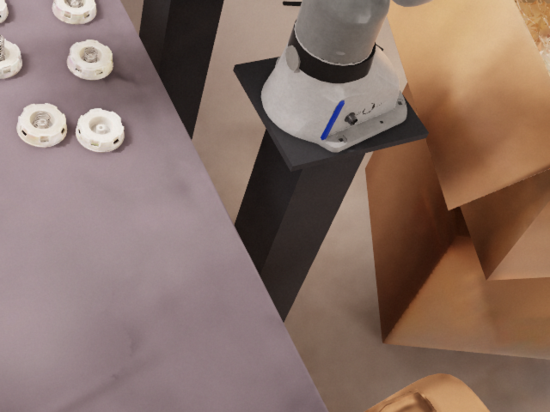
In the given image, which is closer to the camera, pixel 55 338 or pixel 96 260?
pixel 55 338

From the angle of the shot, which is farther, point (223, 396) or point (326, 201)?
point (326, 201)

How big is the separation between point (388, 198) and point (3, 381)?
3.962ft

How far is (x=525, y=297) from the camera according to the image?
180.3 centimetres

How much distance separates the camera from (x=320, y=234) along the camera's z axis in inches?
61.37

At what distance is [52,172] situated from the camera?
1163 mm

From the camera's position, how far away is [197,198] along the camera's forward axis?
118.9 centimetres

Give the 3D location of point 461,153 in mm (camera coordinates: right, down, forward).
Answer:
(295, -84, 1408)

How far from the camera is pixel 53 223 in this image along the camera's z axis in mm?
1117

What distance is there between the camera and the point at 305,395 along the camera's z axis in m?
1.055

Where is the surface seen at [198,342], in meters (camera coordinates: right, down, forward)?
(-0.092, 0.163, 1.065)

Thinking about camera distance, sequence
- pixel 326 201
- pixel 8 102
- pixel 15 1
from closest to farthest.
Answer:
pixel 8 102
pixel 15 1
pixel 326 201

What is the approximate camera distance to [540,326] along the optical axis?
1.904 m

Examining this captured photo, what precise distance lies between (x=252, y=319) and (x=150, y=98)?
37.5 cm

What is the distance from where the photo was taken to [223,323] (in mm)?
1087

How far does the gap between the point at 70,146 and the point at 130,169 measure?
0.087m

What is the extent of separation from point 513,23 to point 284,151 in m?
0.487

